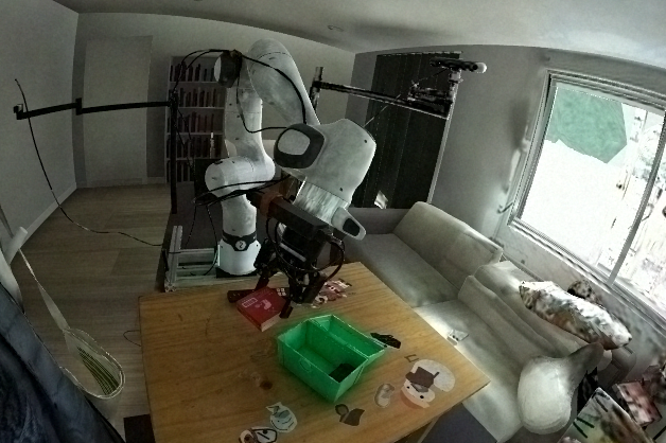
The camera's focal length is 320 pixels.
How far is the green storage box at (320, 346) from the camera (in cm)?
56.6
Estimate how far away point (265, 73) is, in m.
0.593
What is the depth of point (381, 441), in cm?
44.1
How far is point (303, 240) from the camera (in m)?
0.517
